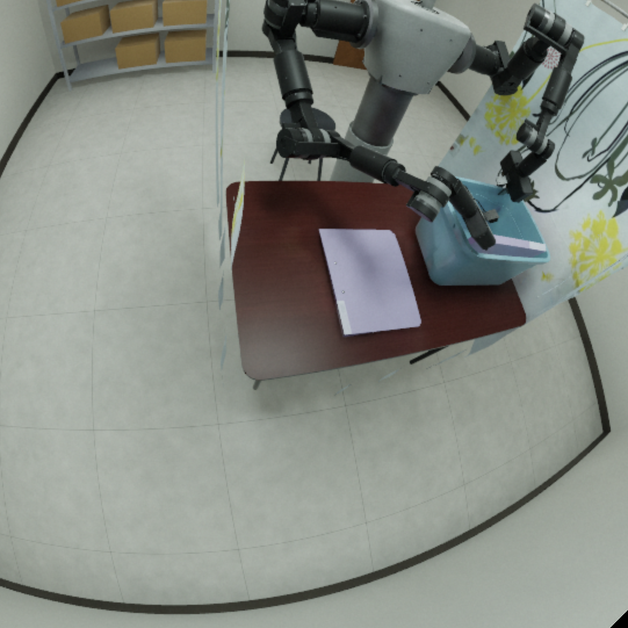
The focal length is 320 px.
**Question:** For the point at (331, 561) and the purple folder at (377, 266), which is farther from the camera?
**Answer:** The point at (331, 561)

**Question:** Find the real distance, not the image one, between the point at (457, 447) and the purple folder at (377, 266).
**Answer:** Roughly 124.4 cm

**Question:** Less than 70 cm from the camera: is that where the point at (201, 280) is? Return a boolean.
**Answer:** False

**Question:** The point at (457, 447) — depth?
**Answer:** Roughly 155.7 cm

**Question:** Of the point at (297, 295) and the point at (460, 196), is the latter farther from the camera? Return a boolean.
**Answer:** False

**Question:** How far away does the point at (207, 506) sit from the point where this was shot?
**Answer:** Roughly 118.8 cm

